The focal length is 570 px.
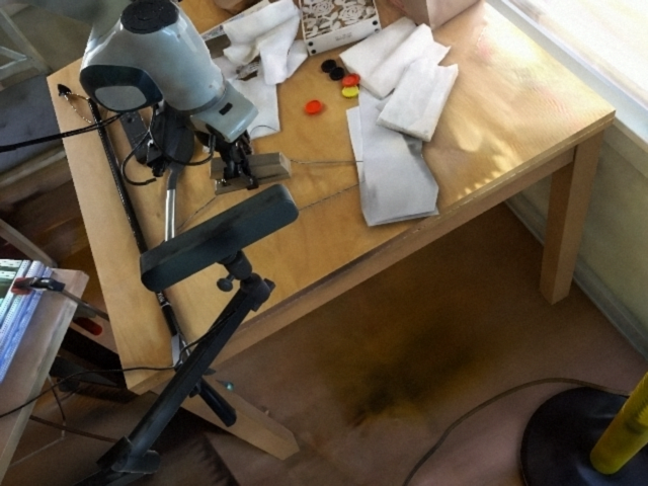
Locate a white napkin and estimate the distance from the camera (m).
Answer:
(247, 32), 1.186 m

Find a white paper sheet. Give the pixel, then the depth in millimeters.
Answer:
[384,179], 956 millimeters

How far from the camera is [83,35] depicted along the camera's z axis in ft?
6.857

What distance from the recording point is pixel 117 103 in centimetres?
76.2

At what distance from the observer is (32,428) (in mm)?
1777

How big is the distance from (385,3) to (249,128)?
40.1 cm

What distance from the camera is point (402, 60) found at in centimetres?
107.5

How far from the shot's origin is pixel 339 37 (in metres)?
1.146

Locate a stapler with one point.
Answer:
[275,161]

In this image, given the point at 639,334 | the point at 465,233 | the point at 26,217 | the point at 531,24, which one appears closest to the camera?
the point at 531,24

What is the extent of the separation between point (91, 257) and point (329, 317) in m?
0.961

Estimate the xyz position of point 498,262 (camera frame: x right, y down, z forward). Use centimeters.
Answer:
(50.3, 5.7, 162.8)

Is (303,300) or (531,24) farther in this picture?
(531,24)

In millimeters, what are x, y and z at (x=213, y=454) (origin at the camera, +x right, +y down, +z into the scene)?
(-309, 589, 1578)

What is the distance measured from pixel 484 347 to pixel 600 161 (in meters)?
0.596

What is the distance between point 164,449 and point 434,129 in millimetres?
1208

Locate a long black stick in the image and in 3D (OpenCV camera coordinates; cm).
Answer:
[126,194], at (-38.2, -9.3, 109.2)

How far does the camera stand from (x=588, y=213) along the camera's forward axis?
1314mm

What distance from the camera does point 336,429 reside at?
1.518 metres

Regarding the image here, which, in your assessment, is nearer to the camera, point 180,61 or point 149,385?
point 180,61

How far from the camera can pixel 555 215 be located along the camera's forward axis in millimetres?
1193

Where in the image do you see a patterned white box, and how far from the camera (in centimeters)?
(354, 34), 114.5 centimeters
